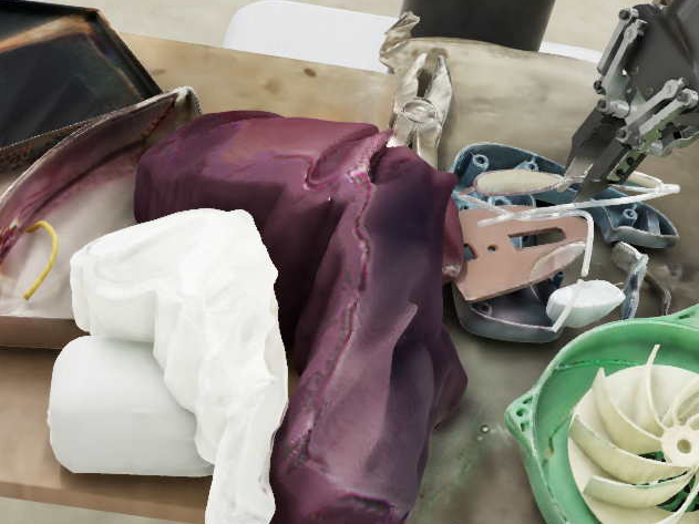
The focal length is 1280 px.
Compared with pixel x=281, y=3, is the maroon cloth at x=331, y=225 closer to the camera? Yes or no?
Yes
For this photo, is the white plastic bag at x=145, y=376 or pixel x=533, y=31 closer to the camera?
The white plastic bag at x=145, y=376
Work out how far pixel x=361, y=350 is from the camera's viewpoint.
69.4 cm
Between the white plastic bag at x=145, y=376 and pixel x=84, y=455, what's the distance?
5.9 cm
